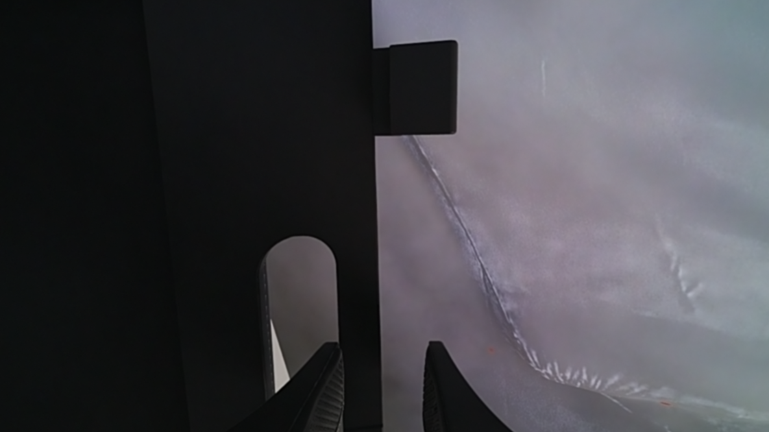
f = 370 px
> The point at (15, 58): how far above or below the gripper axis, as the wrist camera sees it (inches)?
The vertical component of the point at (15, 58)'s offset from the gripper axis, in the wrist image, is 4.0 inches up.
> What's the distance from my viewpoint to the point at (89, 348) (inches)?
Looking through the camera, the point at (89, 348) is about 5.2 inches away.
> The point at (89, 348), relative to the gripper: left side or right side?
From the hand's current position, the point at (89, 348) is to the left.
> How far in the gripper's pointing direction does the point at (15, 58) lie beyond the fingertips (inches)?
The remaining forward travel before the fingers are even with the point at (15, 58) is 0.4 inches.
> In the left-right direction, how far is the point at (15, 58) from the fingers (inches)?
The off-center distance of the point at (15, 58) from the gripper centerline is 4.5 inches left.
